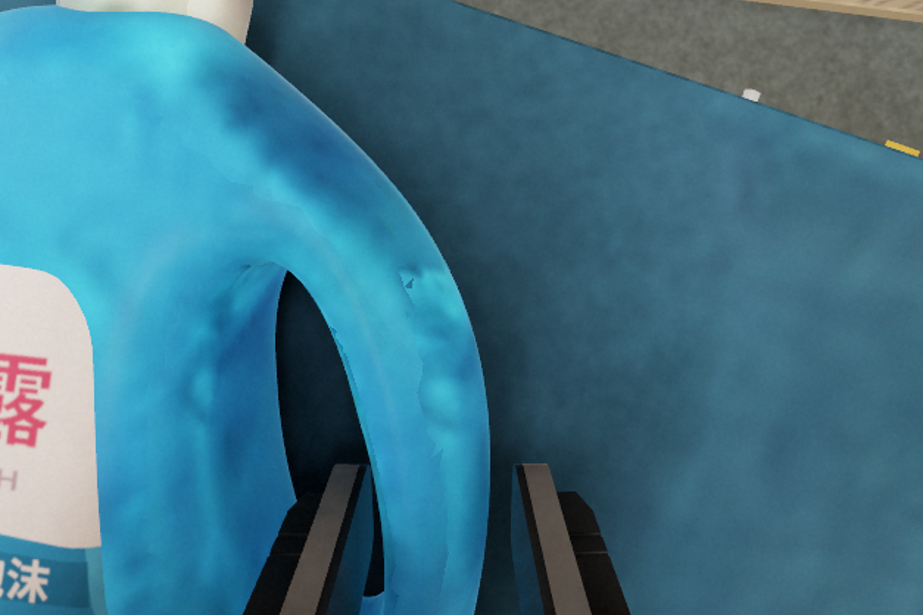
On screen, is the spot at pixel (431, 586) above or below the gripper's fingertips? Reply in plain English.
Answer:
The spot at pixel (431, 586) appears below the gripper's fingertips in the image.
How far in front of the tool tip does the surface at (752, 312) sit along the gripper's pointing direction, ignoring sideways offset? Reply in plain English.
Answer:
The approach-axis offset between the TCP and the surface at (752, 312) is 4.4cm.
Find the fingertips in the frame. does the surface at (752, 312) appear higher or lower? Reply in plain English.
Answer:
In the frame, the surface at (752, 312) appears higher than the fingertips.
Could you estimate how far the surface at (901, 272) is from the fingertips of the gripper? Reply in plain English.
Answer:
The gap from the gripper tips to the surface at (901, 272) is around 13.4cm.
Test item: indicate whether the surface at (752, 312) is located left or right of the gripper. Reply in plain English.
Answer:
For alignment with the surface at (752, 312), the direction of travel is right.
